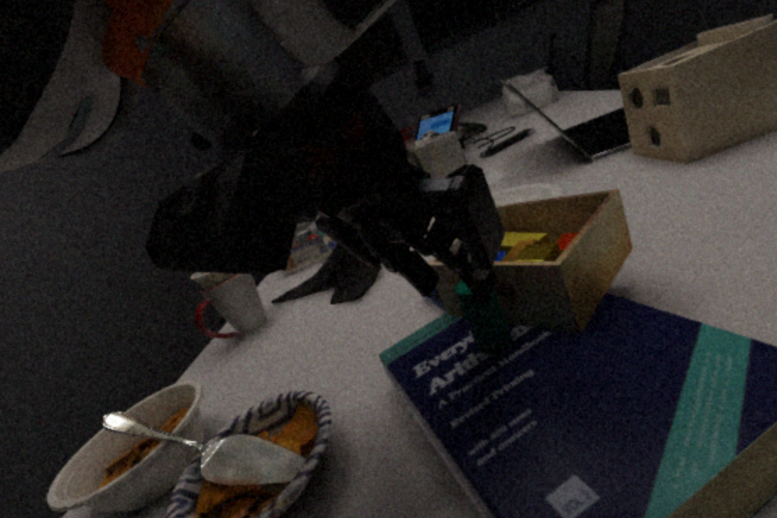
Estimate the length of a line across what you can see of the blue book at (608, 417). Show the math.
Actual span ≈ 18.9 cm
Endpoints: (475, 508), (733, 332)
Span in pixels = √((733 - 475)² + (508 - 332)²) = 312 px
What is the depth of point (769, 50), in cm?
50.0
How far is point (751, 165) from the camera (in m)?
0.482
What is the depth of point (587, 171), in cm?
70.9
